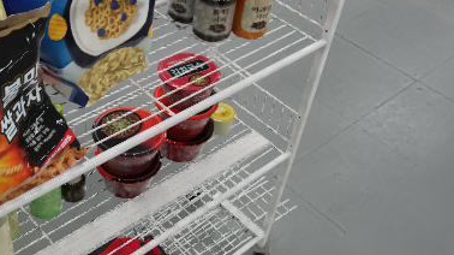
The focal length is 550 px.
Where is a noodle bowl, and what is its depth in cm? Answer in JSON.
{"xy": [142, 182], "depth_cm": 95.0}
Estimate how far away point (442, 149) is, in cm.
174.3
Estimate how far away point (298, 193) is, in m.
1.56
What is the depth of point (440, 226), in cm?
150.9
